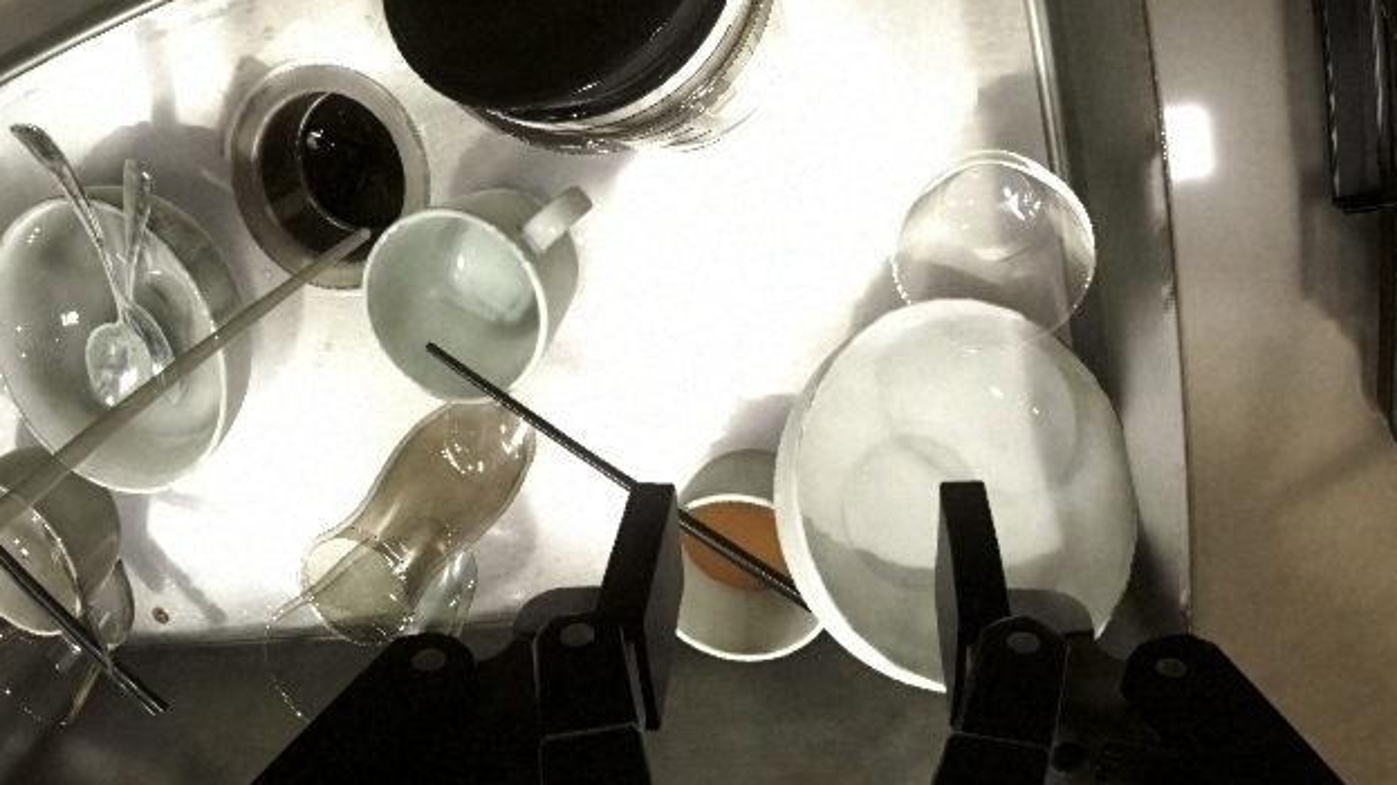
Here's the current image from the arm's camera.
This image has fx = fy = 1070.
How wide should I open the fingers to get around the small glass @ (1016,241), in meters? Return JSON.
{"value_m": 0.075}
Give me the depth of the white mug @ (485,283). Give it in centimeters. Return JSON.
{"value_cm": 42.7}
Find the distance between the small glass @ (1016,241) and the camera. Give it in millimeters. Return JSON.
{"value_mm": 456}
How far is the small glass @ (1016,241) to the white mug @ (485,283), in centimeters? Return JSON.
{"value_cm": 22.6}
